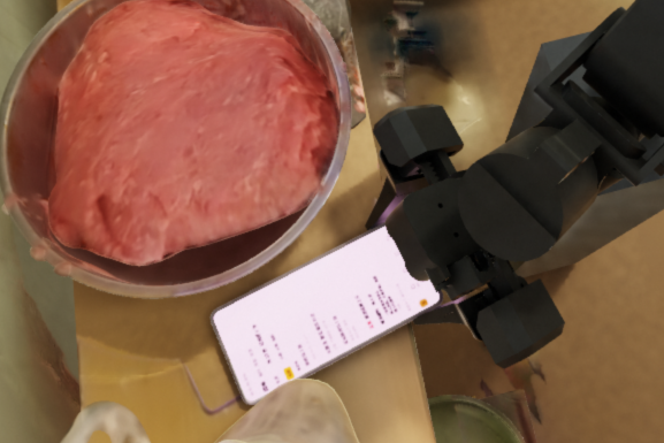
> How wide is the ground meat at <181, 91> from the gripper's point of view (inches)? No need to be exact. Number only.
8
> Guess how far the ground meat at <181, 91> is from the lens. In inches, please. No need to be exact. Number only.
19
